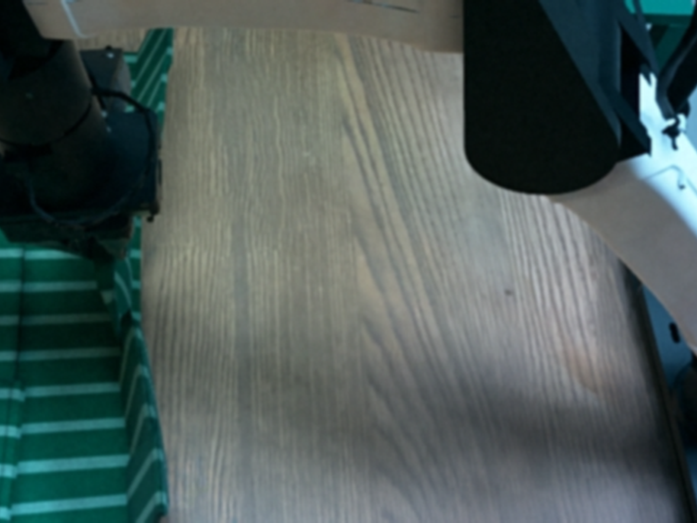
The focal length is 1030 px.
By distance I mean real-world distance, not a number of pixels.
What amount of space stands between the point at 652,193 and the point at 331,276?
33.4 centimetres

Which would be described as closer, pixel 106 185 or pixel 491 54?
pixel 491 54

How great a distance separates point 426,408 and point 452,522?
0.080 meters

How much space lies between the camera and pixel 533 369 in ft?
2.447

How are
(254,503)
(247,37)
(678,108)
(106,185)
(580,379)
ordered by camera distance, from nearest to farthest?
(106,185), (254,503), (580,379), (678,108), (247,37)

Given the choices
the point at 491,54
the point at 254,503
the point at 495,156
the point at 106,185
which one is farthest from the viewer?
the point at 254,503

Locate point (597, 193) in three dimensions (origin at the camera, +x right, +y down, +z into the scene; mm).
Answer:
(112, -30, 463)

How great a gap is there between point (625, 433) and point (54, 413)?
15.51 inches

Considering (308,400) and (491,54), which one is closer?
(491,54)

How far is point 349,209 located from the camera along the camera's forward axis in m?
0.793

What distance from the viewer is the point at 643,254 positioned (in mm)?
515

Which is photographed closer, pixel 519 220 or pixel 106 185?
pixel 106 185

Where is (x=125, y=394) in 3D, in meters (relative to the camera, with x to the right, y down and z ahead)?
(-0.145, 0.087, 0.668)

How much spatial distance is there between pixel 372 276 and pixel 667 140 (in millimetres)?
330

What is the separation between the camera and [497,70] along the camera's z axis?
1.271 feet

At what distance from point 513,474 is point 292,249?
228 millimetres

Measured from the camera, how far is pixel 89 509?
650 millimetres

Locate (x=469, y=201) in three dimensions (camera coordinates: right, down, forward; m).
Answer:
(0.095, -0.047, 0.812)

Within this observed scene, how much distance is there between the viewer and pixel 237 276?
75.2 cm

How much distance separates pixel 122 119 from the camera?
1.911 ft

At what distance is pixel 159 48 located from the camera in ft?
2.539

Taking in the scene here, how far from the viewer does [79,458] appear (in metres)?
0.665

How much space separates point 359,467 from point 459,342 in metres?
0.122
